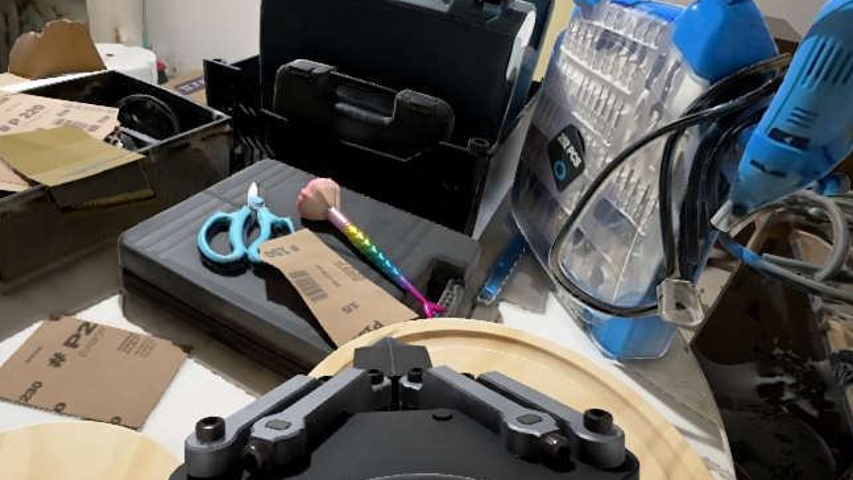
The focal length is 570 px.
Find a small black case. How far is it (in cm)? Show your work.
Location: (314, 82)
Opposite edges: (275, 84), (450, 138)
Span in the image = sqrt((450 - 275)^2 + (138 - 84)^2) = 183 px
Actual span ≈ 21.9 cm
Depth = focal length * actual span / span in the image = 570 * 21.9 / 183 = 68.2 cm
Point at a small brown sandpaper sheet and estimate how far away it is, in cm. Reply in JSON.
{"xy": [86, 379], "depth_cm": 44.2}
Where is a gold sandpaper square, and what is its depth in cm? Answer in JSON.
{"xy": [70, 150], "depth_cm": 56.8}
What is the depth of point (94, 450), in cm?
35.4
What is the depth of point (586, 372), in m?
0.308
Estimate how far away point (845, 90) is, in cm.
34.0
